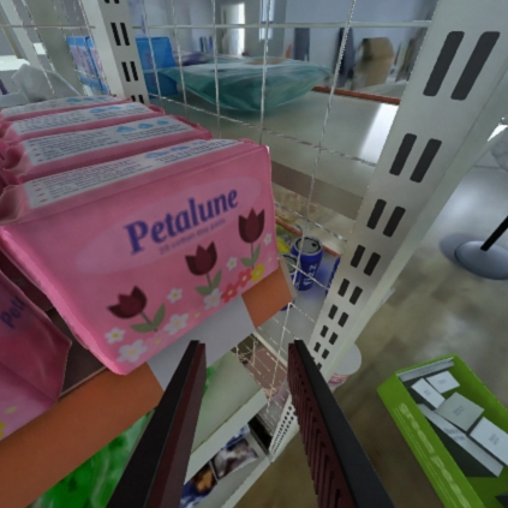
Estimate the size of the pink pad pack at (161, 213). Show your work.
Physical size ≈ 12.4 cm
Edges: (46, 295), (259, 145)
Apparent size = √((259 - 46)² + (295 - 145)²) = 261 px
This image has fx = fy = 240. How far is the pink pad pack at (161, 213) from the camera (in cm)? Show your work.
Depth = focal length × physical size / apparent size = 240 × 12.4 / 261 = 11.4 cm
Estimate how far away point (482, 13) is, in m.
0.078
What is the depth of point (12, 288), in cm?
12.1
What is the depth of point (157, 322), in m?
0.129
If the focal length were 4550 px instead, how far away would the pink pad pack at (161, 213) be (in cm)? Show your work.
Depth = focal length × physical size / apparent size = 4550 × 12.4 / 261 = 216.2 cm
